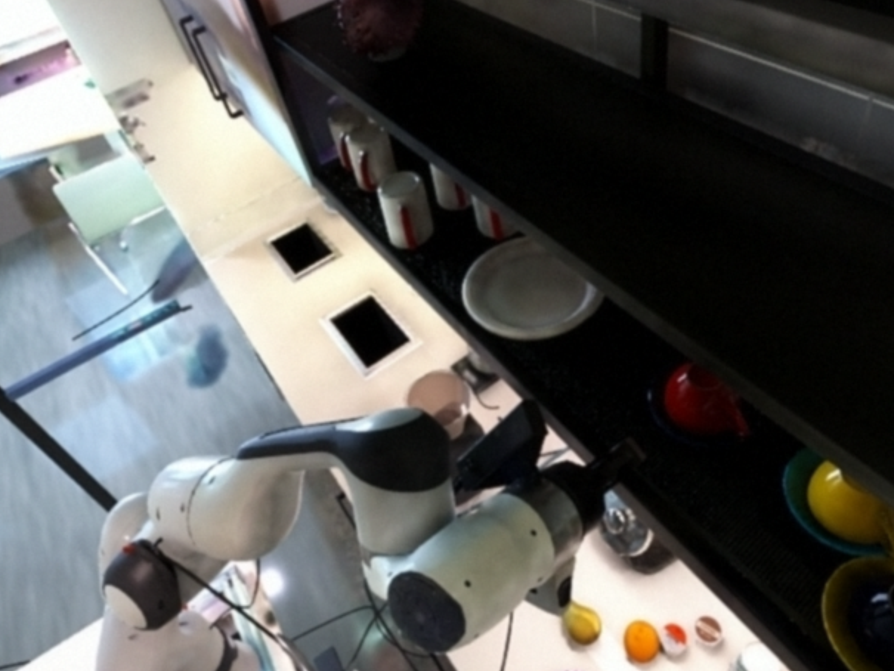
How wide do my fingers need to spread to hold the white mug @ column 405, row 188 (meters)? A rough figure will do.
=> I'd put it at 0.08 metres.
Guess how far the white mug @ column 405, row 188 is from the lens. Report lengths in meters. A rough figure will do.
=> It's about 1.17 metres away.
